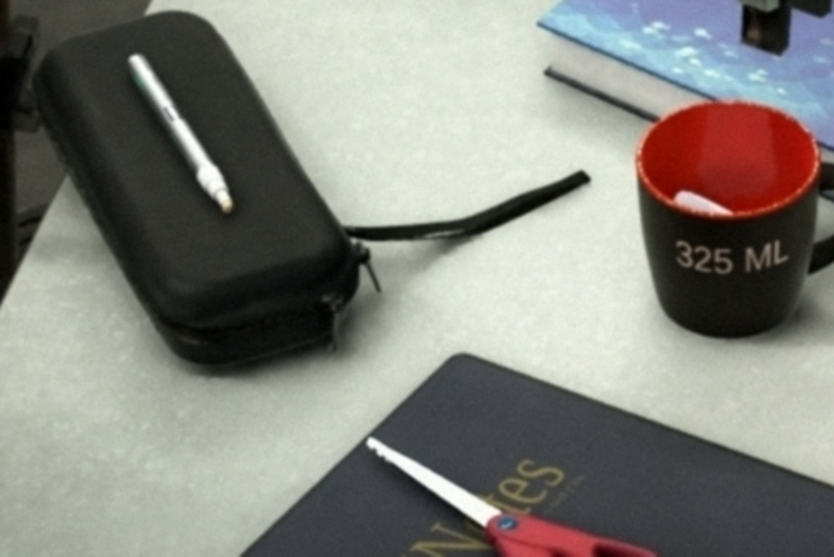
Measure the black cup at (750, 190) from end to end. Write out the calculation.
Physical size ≈ 10.7 cm
Edges: (654, 287), (810, 131)
Apparent size = √((810 − 654)² + (287 − 131)²) = 221 px
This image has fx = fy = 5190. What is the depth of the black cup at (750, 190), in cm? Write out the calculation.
Depth = focal length × physical size ÷ apparent size = 5190 × 10.7 ÷ 221 = 251.3 cm
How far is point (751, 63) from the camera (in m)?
2.630
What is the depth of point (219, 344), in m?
2.480
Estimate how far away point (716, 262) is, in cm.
247.2
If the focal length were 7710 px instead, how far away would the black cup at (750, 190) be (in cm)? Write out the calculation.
Depth = focal length × physical size ÷ apparent size = 7710 × 10.7 ÷ 221 = 373.3 cm
